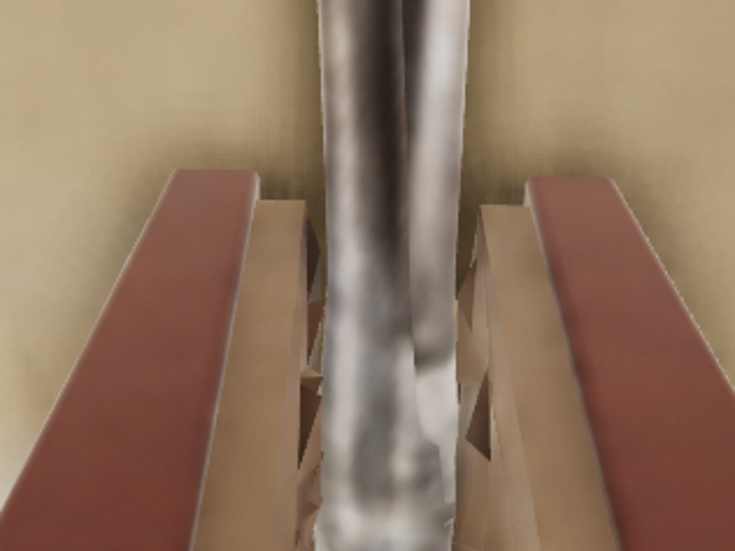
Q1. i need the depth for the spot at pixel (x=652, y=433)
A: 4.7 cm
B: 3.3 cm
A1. A

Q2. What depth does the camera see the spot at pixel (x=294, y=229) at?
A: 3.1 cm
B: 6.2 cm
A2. B

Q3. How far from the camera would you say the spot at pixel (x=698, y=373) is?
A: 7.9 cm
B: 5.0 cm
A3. B

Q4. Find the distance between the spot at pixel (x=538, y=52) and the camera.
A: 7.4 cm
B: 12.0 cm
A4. A

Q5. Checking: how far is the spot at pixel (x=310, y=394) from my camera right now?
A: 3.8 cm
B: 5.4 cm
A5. B

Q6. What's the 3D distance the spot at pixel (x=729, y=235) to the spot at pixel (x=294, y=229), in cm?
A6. 2.6 cm

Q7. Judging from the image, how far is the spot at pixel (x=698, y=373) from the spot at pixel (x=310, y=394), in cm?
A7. 1.2 cm

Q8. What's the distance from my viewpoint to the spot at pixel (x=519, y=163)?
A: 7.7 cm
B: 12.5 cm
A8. A

